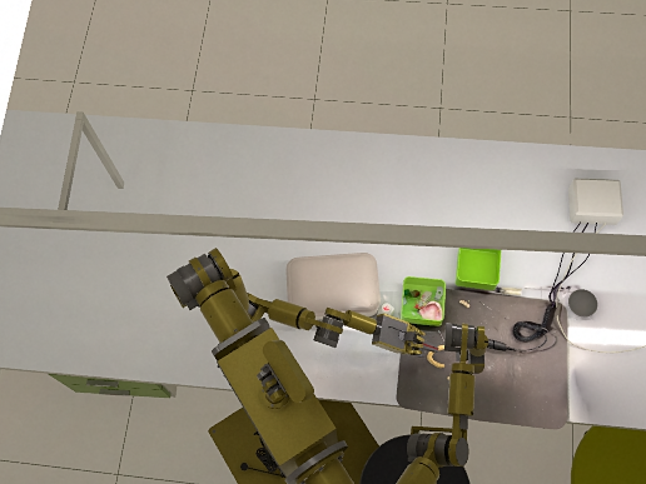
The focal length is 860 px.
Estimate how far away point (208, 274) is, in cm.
231.1
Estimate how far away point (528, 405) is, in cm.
261.2
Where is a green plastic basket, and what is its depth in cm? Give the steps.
Location: (418, 282)
Edges: (421, 323), (425, 277)
Size in pixels = sqrt((425 - 421)^2 + (323 - 277)^2) = 46 px
Real size ≈ 14.8 cm
Depth = focal length * real size / size in pixels = 860 * 14.8 / 46 = 276.7 cm
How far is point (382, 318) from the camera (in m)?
2.55
